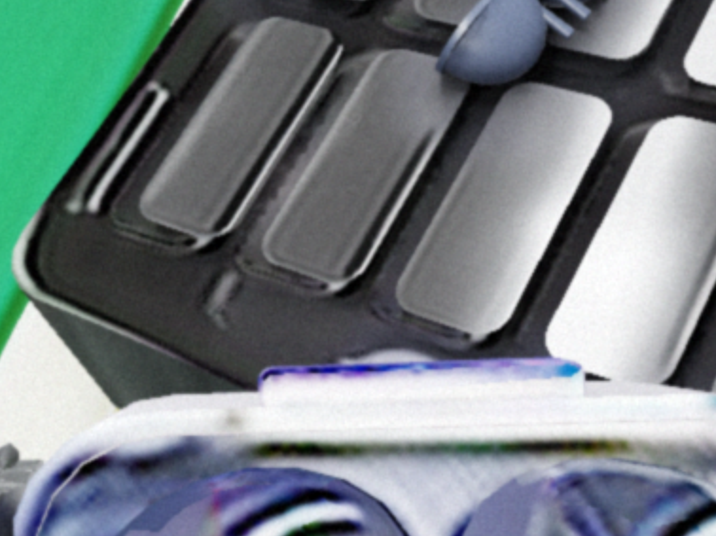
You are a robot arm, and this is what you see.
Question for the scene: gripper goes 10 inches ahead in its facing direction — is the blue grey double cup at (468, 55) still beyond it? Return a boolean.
false

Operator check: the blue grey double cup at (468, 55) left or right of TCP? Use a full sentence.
The lateral correction needed for the blue grey double cup at (468, 55) is to the right.

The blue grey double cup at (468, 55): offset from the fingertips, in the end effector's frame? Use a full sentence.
Measured from the fingertips in gripper coordinates, the blue grey double cup at (468, 55) lies 1.2 inches to the right, 0.8 inches down and 7.6 inches forward.

